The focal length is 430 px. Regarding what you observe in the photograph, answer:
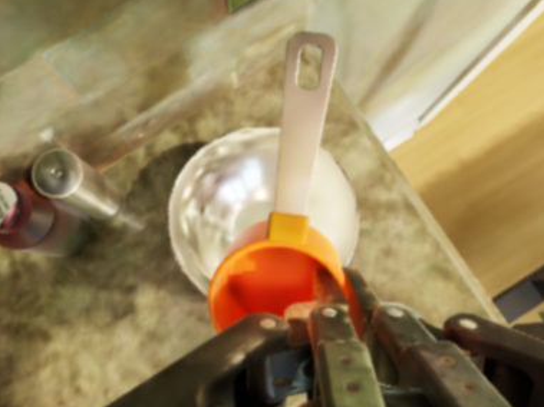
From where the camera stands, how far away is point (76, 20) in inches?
7.73

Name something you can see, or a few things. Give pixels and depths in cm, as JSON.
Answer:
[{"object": "metallic cylinder", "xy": [69, 175], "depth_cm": 25.3}, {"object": "orange utensil", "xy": [276, 273], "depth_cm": 18.3}]

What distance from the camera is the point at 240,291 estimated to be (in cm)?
18.6

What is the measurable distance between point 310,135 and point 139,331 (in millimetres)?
234

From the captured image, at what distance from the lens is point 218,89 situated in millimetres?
338

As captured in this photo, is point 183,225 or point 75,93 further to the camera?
point 183,225

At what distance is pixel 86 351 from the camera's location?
12.11 inches

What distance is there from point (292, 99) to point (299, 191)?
0.099 ft

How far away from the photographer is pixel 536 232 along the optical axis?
4.233 ft

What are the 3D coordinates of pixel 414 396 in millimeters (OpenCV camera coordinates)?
(31, 42, 92)

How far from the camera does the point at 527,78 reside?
1.39 meters

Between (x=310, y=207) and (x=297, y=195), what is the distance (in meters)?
0.17

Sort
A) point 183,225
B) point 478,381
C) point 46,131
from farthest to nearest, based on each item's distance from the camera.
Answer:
point 183,225
point 46,131
point 478,381

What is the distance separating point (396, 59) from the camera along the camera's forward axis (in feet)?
2.02

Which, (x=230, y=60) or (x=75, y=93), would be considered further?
(x=230, y=60)

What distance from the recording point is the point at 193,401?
8.5cm

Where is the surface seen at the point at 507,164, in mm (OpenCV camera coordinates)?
(695, -111, 1329)

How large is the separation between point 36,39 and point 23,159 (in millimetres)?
95
